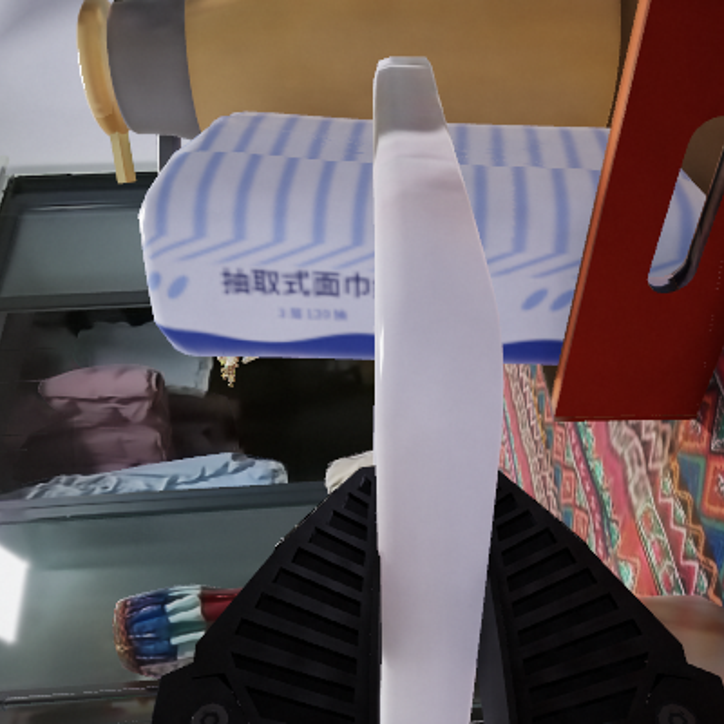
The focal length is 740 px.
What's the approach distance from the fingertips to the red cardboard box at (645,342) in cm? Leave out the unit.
15.8
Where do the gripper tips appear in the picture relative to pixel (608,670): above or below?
above
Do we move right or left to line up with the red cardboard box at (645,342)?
right
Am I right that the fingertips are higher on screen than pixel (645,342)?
no
